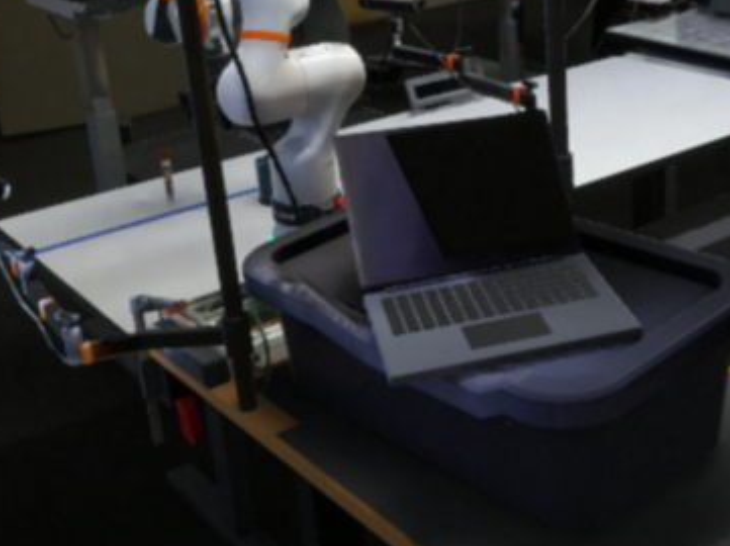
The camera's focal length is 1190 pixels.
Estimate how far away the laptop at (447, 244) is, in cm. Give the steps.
Real size: about 29.9 cm
Opposite edges: (355, 263), (572, 219)
Apparent size = sqrt((572 - 355)^2 + (263 - 219)^2) = 221 px
Distance = focal length * real size / apparent size = 1190 * 29.9 / 221 = 161.0 cm
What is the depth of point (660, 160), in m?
2.669
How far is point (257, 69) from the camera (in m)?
1.880
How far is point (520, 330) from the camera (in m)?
1.429
